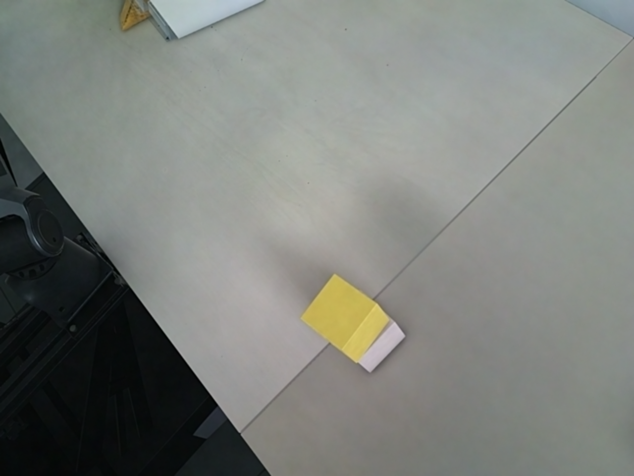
Checking: how far is the yellow cube near (342, 303) from the white cube near (395, 335)?
3.9 inches
How much distance separates the camera from the yellow cube near (342, 303)?
27.2 inches
Say the depth of the surface at (404, 443).
28.9 inches
Straight-line distance, the surface at (96, 181) to the surface at (404, 443)?
24.2 inches
Work out how far the surface at (321, 78) is from the surface at (59, 322).
19.7 inches
